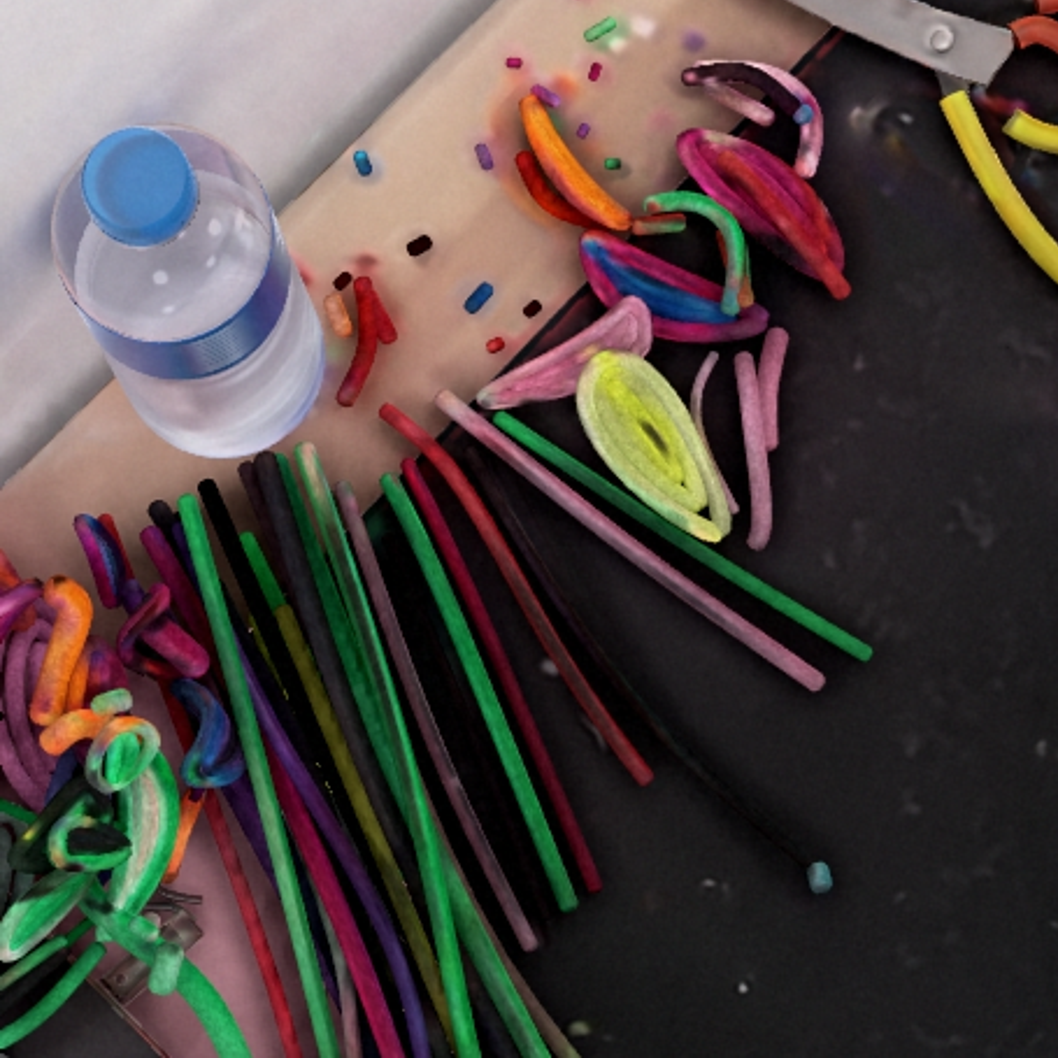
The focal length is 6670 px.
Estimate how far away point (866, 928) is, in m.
2.010
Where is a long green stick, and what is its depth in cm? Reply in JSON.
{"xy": [259, 766], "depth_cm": 198.6}
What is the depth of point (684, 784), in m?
2.021
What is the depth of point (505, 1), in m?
2.083
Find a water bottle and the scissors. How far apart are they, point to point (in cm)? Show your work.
Water bottle: at (189, 338), depth ≈ 189.5 cm
Scissors: at (859, 10), depth ≈ 206.6 cm
Offset in the image plane ≈ 21.6 cm
Depth offset = 206.6 − 189.5 = 17.1 cm
Total distance = √(offset in the image plane² + depth offset²) = √(21.6² + 17.1²) = 27.5 cm
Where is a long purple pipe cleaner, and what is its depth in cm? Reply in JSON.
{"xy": [387, 940], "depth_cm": 197.8}
